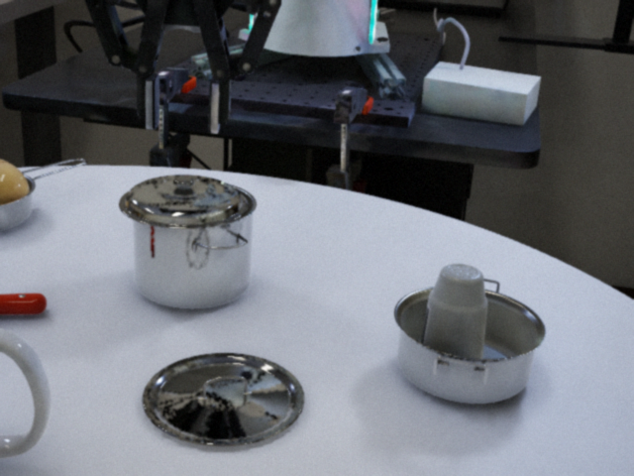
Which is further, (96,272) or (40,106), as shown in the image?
(40,106)

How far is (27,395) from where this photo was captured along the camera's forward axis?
0.56 meters

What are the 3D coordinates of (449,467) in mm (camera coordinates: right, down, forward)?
(76, 132, 525)

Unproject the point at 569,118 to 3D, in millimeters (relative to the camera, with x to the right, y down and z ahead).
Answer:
(575, -272, 2083)

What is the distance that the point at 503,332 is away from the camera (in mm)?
645

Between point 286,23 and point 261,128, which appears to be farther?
point 286,23

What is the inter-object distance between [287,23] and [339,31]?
60 mm

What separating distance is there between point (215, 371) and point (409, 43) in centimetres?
85.2

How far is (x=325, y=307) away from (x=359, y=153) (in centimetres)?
36.3

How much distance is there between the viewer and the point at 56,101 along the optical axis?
1.01 m

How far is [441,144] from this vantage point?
939 millimetres

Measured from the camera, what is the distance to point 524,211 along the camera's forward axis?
2189mm

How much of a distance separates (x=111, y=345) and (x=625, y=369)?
35.5 centimetres

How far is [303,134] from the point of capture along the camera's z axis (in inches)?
38.04

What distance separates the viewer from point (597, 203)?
2149 mm

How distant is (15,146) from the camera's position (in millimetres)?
2374

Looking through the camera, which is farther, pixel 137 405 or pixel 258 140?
pixel 258 140
